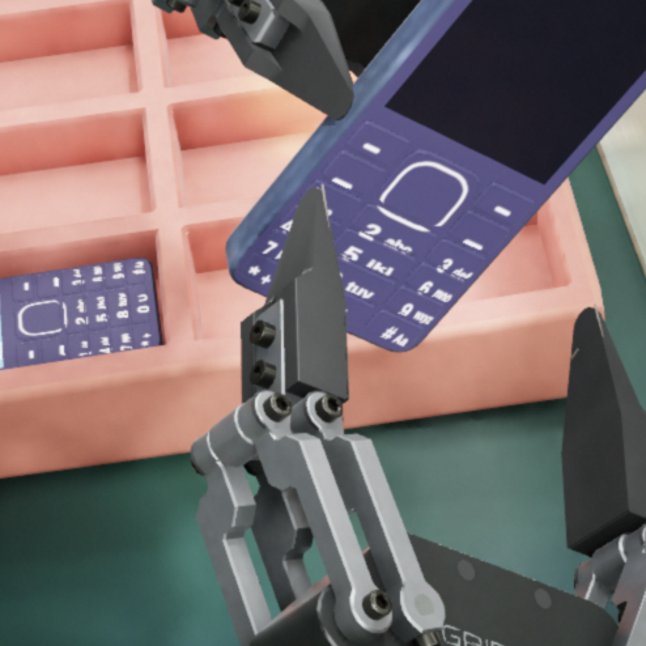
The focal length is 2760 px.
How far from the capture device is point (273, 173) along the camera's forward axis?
1111mm

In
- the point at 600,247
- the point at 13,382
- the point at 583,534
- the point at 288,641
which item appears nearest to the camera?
the point at 288,641

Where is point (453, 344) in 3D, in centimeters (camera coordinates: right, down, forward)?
(4.7, 0.8, 100.7)

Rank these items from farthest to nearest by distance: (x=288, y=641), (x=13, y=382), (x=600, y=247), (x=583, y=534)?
(x=600, y=247) → (x=13, y=382) → (x=583, y=534) → (x=288, y=641)

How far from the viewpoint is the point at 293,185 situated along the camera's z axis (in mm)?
628

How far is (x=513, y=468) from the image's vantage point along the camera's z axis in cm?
101.2

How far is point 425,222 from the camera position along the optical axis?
0.638 meters

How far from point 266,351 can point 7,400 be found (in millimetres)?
446

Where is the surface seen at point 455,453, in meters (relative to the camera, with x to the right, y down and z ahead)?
(0.049, 0.048, 1.020)

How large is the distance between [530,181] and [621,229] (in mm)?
470

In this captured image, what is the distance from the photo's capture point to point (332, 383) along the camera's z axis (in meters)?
0.558

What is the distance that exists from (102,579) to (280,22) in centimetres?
38.9

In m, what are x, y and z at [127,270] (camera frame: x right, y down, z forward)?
(-0.075, -0.020, 1.055)

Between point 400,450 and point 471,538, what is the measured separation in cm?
5.1

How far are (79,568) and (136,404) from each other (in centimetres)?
6.3

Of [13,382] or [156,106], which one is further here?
[156,106]

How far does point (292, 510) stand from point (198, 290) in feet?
1.682

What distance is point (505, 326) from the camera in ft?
3.295

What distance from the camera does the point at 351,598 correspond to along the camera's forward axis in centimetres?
52.2

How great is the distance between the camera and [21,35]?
117.1 centimetres

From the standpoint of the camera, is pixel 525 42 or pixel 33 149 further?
pixel 33 149

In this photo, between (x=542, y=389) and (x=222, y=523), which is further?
(x=542, y=389)

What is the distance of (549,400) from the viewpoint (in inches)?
40.75
